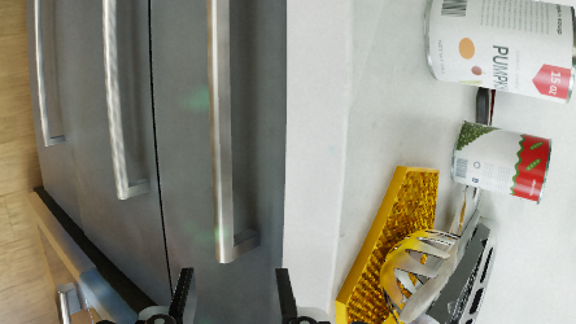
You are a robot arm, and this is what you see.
required lateral move for the pumpkin can at (528, 30)	right
the pumpkin can at (528, 30) depth (from camera)	172 millimeters
jaw alignment to point (388, 161)	right 95 millimeters, up 44 millimeters
jaw tips to point (446, 208) forward along the approach axis	216 millimeters
L/R of point (446, 208) w.r.t. gripper	right
